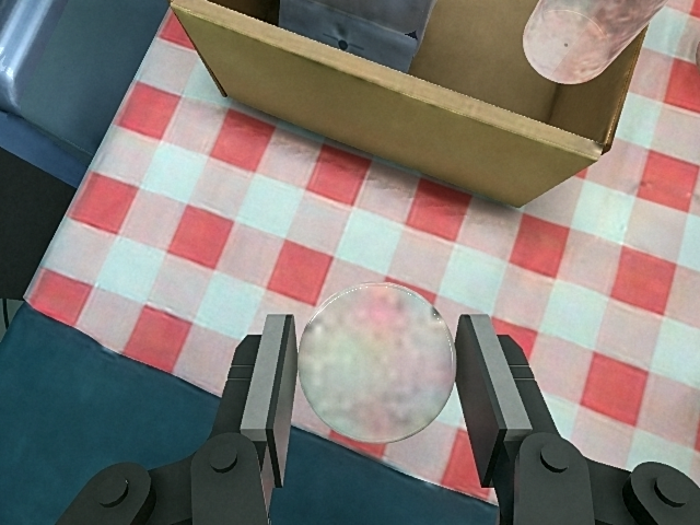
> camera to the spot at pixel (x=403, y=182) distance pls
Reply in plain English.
The scene depth at the spot at pixel (x=403, y=182) is 13.7 in.
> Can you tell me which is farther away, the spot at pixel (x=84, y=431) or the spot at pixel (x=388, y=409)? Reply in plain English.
Ranking the spot at pixel (x=84, y=431) and the spot at pixel (x=388, y=409) by depth, the farther comes out as the spot at pixel (x=84, y=431).
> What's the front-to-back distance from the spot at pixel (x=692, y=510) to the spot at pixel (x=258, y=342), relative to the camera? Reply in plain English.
The range offset of the spot at pixel (x=258, y=342) beyond the spot at pixel (x=692, y=510) is 1.5 in.
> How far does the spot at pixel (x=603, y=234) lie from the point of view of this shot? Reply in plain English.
In camera coordinates, the spot at pixel (x=603, y=234) has a depth of 13.4 in.
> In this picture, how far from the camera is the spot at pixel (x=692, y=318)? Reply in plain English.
The spot at pixel (x=692, y=318) sits 12.9 in from the camera.
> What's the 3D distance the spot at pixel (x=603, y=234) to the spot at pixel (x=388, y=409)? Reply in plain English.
The actual distance between the spot at pixel (x=603, y=234) and the spot at pixel (x=388, y=409) is close to 11.4 in.
